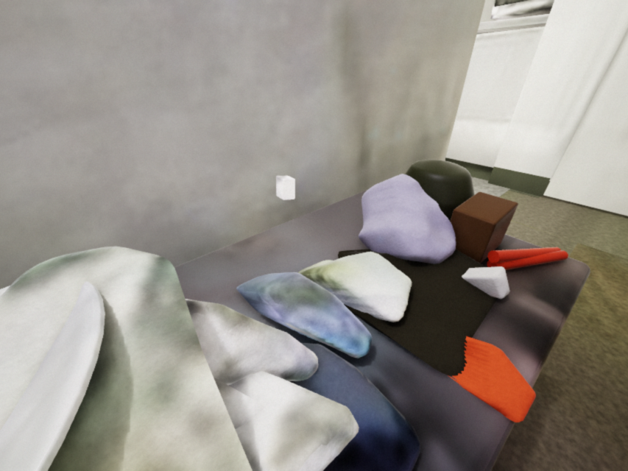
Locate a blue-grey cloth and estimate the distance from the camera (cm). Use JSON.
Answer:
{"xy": [281, 293], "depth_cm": 25.3}

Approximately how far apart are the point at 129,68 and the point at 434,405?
1.549 ft

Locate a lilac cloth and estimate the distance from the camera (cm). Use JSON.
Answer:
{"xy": [421, 221], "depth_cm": 34.6}

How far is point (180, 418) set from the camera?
100mm

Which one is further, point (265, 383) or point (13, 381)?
point (265, 383)

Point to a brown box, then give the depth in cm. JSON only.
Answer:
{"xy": [489, 226], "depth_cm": 33.2}

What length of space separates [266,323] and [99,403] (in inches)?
7.87

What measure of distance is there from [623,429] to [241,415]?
909 mm

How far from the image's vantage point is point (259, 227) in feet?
1.632

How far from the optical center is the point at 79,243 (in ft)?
1.078

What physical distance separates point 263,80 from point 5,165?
0.323 metres

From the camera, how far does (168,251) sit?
40.6 cm

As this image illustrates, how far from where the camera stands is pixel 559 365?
68.1 cm

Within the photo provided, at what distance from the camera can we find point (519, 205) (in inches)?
57.17

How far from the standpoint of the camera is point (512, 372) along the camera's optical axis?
226 millimetres

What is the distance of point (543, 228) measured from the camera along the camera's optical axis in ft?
4.082

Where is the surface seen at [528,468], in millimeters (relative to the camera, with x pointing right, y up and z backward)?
(436, -475, -510)

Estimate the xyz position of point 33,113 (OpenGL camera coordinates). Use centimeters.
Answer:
(-29.2, 12.7, -26.0)

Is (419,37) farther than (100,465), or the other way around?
(419,37)

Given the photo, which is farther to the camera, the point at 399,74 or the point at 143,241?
the point at 399,74

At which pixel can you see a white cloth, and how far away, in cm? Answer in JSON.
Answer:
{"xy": [371, 277], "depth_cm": 28.6}
